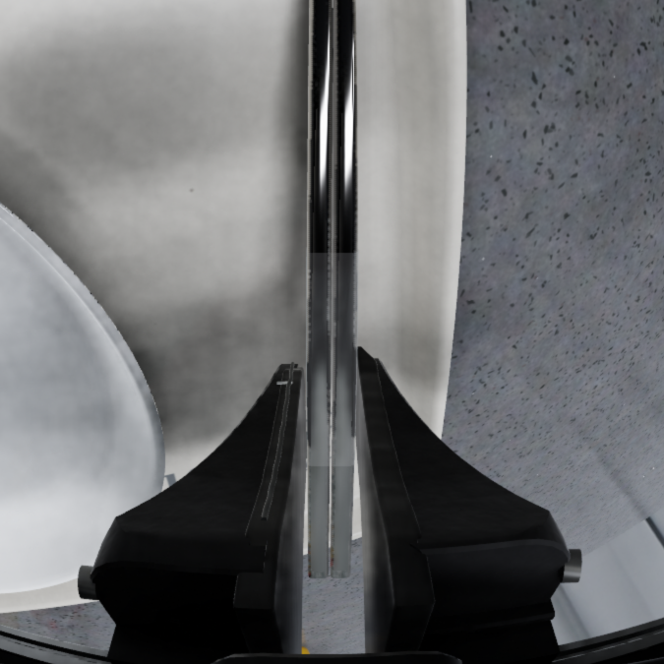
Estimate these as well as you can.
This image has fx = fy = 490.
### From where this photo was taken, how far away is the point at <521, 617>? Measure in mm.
That's 59 mm.

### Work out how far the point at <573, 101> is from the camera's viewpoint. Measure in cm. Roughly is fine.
Roughly 12 cm from the viewpoint.

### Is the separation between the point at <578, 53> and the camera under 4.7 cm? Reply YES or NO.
NO

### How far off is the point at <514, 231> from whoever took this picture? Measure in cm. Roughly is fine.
15 cm or so.

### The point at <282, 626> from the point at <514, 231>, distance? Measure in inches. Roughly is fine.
Estimated: 5 in.

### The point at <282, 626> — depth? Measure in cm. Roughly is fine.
The point at <282, 626> sits about 5 cm away.

